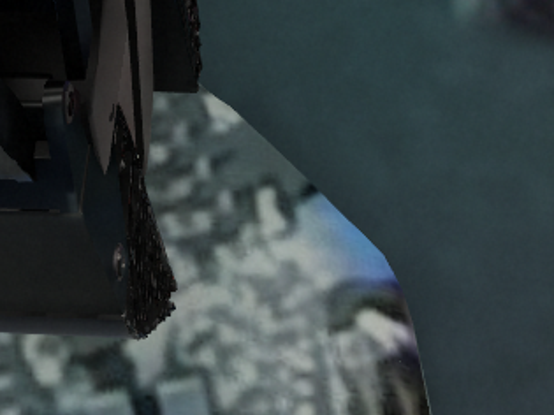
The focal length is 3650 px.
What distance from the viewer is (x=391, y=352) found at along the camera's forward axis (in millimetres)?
625

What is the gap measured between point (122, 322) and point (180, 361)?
9.0 cm

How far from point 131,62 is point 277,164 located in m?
0.09

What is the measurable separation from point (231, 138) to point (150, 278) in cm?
9.1

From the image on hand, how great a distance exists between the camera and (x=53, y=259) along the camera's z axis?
1.695 ft

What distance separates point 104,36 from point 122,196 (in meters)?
0.03

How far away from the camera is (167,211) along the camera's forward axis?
635 millimetres

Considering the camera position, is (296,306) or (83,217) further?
(296,306)

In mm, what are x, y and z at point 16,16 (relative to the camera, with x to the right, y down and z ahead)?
(-36, -27, 510)

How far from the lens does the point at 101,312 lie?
531 millimetres

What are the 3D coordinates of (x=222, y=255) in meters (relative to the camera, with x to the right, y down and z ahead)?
(-0.009, 0.008, 0.632)

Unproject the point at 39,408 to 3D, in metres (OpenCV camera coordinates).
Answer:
(-0.040, 0.034, 0.617)

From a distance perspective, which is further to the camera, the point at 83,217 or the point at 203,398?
the point at 203,398

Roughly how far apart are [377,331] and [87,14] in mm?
140

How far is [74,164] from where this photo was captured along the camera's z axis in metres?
0.50

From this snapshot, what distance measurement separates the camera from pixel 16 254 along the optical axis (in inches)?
20.31

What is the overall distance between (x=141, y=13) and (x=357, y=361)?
9.5 cm

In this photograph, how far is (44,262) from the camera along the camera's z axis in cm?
51.8

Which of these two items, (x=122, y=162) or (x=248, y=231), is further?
(x=248, y=231)

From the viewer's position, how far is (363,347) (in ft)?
2.05

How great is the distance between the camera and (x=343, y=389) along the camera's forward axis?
62.1cm
